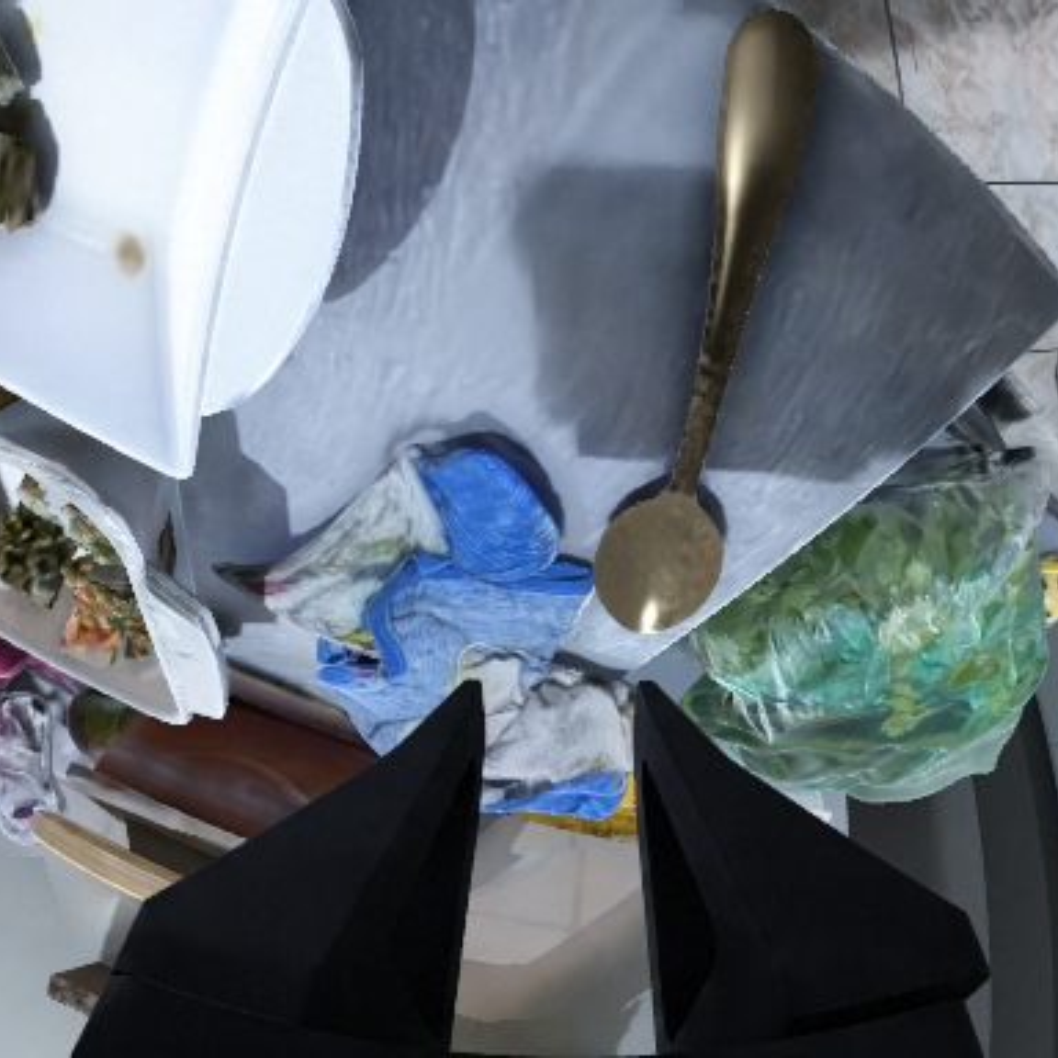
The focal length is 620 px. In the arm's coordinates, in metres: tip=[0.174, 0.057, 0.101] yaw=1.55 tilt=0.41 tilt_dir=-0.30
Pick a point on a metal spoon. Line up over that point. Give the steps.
Metal spoon: at (781, 73)
Spot straight below the gripper: (596, 435)
Gap right in the picture: about 0.032 m
Gap up in the picture: about 0.097 m
Picture right, in the arm's axes = (cos(yaw), sin(yaw)) = (cos(1.55), sin(1.55)) = (0.021, 1.000)
Picture up, in the arm's axes = (-sin(yaw), cos(yaw)) = (-1.000, 0.021)
Move = gap right * picture right + gap up * picture up = 0.032 * (0.021, 1.000) + 0.097 * (-1.000, 0.021) = (-0.096, 0.034) m
Goal = tip + move = (0.174, 0.057) + (-0.096, 0.034) = (0.078, 0.091) m
Distance to move = sqrt((-0.096)^2 + 0.034^2) = 0.102 m
Already lined up (within 0.02 m)? 0.102 >= 0.02, so no
